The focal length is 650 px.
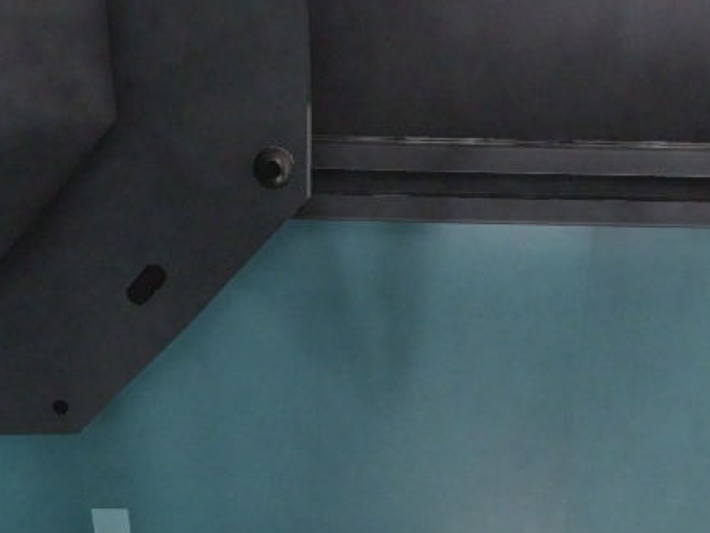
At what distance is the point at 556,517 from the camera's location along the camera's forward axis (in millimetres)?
201

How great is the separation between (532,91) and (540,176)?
0.085 ft

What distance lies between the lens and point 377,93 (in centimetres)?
17.8

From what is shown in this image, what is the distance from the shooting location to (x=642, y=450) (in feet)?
0.63

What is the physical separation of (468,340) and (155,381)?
9.5 cm

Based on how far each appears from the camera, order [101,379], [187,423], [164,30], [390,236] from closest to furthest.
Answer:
[164,30]
[101,379]
[390,236]
[187,423]

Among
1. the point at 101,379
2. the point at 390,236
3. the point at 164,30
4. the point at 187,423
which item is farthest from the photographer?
the point at 187,423

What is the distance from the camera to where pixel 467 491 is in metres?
0.20

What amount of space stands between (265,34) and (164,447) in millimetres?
132

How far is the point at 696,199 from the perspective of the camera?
0.529ft

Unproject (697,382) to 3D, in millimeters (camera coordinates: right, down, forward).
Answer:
(102, 35, 185)

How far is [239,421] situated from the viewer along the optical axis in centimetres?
20.1

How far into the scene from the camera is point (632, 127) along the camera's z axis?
0.17 metres

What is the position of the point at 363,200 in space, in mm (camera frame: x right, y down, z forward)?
(2, -16, 164)

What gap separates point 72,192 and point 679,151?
14.1 centimetres

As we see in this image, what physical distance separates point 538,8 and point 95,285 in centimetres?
12.9

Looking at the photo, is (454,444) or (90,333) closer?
(90,333)

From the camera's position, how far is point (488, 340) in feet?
0.61

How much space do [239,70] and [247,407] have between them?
0.10 meters

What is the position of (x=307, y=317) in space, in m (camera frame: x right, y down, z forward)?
(-0.013, 0.015, 0.190)

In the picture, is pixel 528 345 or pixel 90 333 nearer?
pixel 90 333

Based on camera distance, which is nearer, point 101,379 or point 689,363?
point 101,379

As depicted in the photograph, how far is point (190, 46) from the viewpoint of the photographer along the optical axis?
5.39 inches
